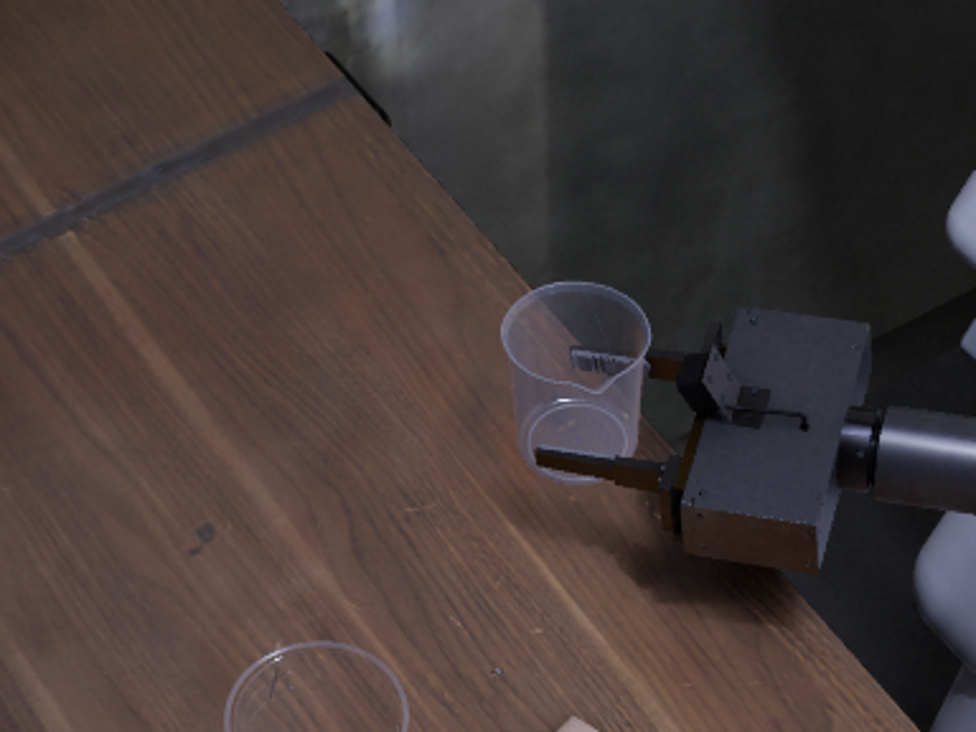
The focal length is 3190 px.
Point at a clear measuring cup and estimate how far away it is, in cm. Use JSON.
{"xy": [590, 413], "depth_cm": 173.7}
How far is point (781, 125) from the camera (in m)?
2.72
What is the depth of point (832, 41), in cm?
267.6
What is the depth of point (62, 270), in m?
2.00
